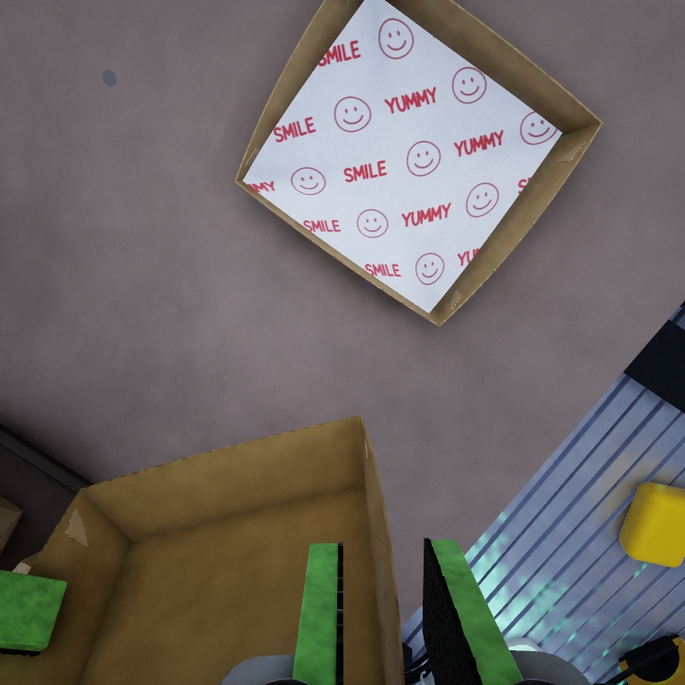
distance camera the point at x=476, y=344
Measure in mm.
286 mm
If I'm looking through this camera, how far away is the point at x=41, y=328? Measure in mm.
328 mm
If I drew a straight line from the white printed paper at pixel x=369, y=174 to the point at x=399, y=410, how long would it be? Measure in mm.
156 mm
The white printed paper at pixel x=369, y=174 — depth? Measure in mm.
262 mm
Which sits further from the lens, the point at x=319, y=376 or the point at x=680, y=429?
the point at x=680, y=429
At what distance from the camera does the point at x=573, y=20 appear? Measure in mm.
229 mm
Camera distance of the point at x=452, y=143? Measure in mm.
250 mm
